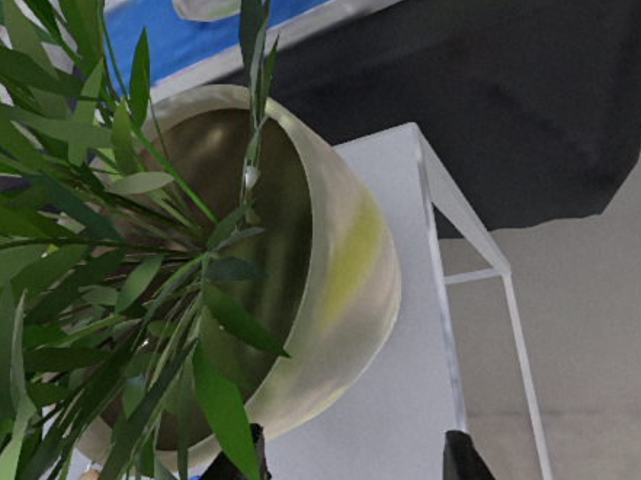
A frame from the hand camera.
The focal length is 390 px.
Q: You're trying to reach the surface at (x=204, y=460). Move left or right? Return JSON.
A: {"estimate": "left"}
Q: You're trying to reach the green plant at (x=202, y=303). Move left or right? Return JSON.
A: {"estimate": "left"}
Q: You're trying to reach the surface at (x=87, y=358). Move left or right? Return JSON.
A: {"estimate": "left"}
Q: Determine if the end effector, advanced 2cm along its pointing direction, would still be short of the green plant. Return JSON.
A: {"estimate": false}
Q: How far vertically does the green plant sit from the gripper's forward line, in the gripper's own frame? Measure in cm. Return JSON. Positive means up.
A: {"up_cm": 3.2}
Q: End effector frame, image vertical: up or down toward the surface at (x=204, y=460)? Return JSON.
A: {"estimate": "down"}
